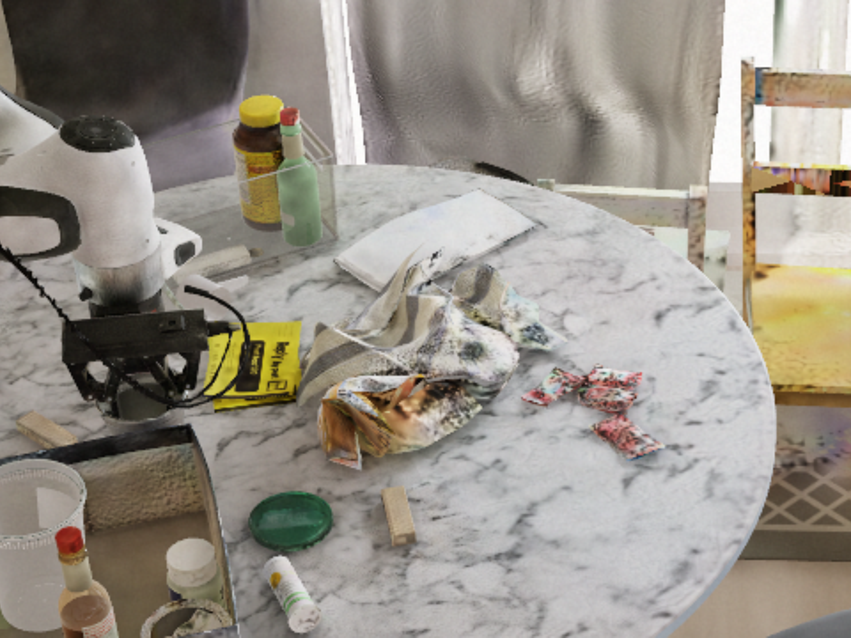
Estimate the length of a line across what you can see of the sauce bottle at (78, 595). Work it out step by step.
Physical size ≈ 4.3 cm
Opposite edges: (58, 599), (105, 590)
Apparent size = √((105 − 58)² + (599 − 590)²) = 48 px
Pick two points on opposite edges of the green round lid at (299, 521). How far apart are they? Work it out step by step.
Physical size ≈ 8.8 cm
Opposite edges: (248, 521), (333, 521)
Apparent size = 333 − 248 = 85 px
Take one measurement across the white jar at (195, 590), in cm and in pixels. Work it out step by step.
Physical size ≈ 5.2 cm
Opposite edges: (168, 595), (223, 586)
Apparent size = √((223 − 168)² + (595 − 586)²) = 56 px
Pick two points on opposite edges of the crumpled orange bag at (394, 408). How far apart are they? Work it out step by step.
Physical size ≈ 8.6 cm
Opposite edges: (383, 375), (409, 451)
Apparent size = √((409 − 383)² + (451 − 375)²) = 80 px
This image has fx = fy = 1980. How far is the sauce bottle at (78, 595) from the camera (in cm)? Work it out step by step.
Distance from the camera = focal length × physical size ÷ apparent size = 1980 × 4.3 ÷ 48 = 177.4 cm
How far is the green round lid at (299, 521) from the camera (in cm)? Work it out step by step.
Distance from the camera = focal length × physical size ÷ apparent size = 1980 × 8.8 ÷ 85 = 205.0 cm
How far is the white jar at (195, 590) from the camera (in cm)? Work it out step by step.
Distance from the camera = focal length × physical size ÷ apparent size = 1980 × 5.2 ÷ 56 = 183.9 cm
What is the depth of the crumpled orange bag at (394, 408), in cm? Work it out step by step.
Distance from the camera = focal length × physical size ÷ apparent size = 1980 × 8.6 ÷ 80 = 212.8 cm
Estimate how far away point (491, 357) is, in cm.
219.1
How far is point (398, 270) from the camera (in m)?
2.36
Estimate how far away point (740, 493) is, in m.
2.04
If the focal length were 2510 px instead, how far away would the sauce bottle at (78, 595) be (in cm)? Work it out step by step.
Distance from the camera = focal length × physical size ÷ apparent size = 2510 × 4.3 ÷ 48 = 224.9 cm
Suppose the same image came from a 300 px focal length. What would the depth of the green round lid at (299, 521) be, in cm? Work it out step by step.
Distance from the camera = focal length × physical size ÷ apparent size = 300 × 8.8 ÷ 85 = 31.1 cm
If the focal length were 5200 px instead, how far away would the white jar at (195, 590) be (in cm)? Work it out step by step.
Distance from the camera = focal length × physical size ÷ apparent size = 5200 × 5.2 ÷ 56 = 482.9 cm
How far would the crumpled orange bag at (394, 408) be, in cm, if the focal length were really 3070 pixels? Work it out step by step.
Distance from the camera = focal length × physical size ÷ apparent size = 3070 × 8.6 ÷ 80 = 330.0 cm
